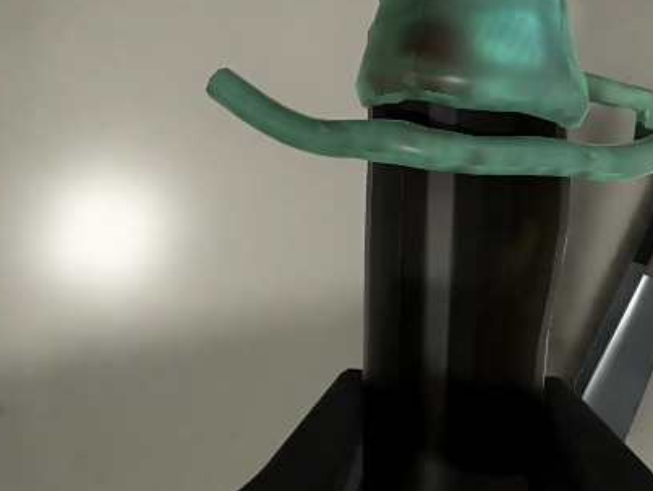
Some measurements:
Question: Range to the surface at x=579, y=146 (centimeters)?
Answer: 9.4 centimeters

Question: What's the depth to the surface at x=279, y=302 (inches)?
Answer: 8.1 inches

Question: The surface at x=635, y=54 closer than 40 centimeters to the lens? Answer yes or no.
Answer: Yes

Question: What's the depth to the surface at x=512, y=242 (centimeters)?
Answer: 9.5 centimeters

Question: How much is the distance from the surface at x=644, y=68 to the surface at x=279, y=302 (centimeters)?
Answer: 9.5 centimeters

